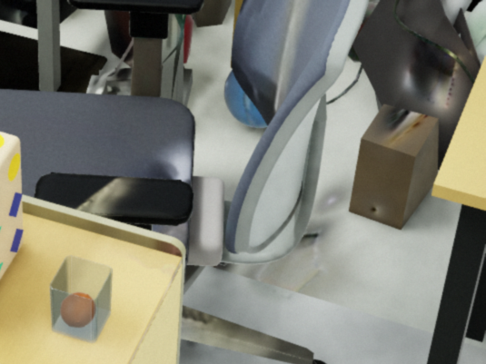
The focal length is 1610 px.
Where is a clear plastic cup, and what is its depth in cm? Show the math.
Location: (72, 324)
Opposite edges: (69, 336), (91, 260)
Apparent size = √((91 − 69)² + (336 − 260)²) = 79 px
Real size ≈ 9.5 cm
Distance = focal length × real size / apparent size = 1610 × 9.5 / 79 = 193.6 cm
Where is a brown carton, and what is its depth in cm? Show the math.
Location: (408, 137)
Opposite edges: (381, 223), (411, 110)
Apparent size = √((411 − 381)² + (223 − 110)²) = 117 px
Real size ≈ 25.4 cm
Distance = focal length × real size / apparent size = 1610 × 25.4 / 117 = 349.5 cm
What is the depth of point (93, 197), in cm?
251.5
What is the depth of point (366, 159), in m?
3.416
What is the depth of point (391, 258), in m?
3.438
